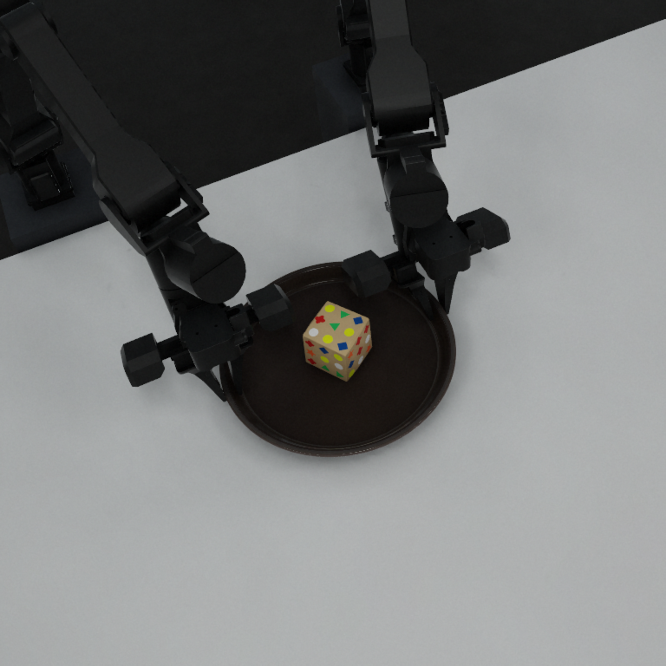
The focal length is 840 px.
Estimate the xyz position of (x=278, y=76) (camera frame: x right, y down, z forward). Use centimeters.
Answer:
(-16.5, -78.1, 255.1)

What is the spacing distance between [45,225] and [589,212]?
0.728 m

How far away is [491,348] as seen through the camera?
97.4 centimetres

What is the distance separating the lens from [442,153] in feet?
3.864

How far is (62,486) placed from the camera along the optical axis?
0.927 metres

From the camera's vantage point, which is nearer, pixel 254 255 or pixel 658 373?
pixel 658 373

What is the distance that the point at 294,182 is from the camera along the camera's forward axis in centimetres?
117.6

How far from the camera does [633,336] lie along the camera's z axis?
3.160 feet

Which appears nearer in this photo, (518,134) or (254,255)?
(254,255)

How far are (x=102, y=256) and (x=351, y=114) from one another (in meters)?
0.409

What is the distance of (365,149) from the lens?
120.0cm

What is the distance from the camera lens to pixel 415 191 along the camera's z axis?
80.2 cm

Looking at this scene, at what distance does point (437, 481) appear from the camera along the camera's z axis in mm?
881

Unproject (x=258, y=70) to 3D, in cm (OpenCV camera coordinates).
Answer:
(-22.9, -80.9, 258.0)

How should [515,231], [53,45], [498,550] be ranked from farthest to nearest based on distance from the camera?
[515,231] > [498,550] > [53,45]

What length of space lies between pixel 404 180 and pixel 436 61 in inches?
73.19

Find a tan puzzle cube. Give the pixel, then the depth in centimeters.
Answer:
[344,339], 91.4 centimeters

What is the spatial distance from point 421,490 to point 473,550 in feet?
0.269
